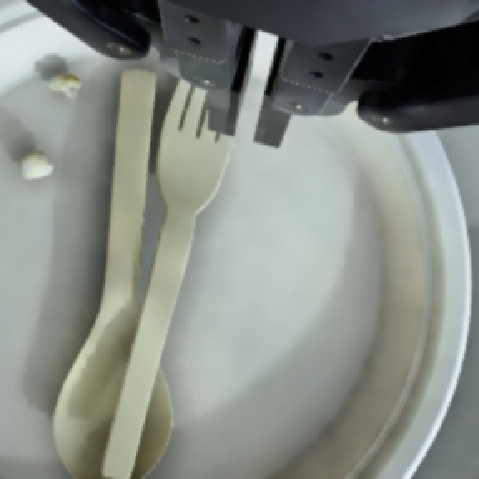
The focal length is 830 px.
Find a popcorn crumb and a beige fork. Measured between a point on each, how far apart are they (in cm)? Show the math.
Popcorn crumb: pixel (44, 165), depth ≈ 28.1 cm
Beige fork: pixel (178, 163), depth ≈ 28.9 cm
Difference in the image plane ≈ 4.4 cm
Depth difference = 28.9 − 28.1 = 0.8 cm
Distance = √(difference in the image plane² + depth difference²) = √(4.4² + 0.8²) = 4.5 cm
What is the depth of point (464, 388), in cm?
29.9
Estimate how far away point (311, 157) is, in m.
0.30
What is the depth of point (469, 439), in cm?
29.6
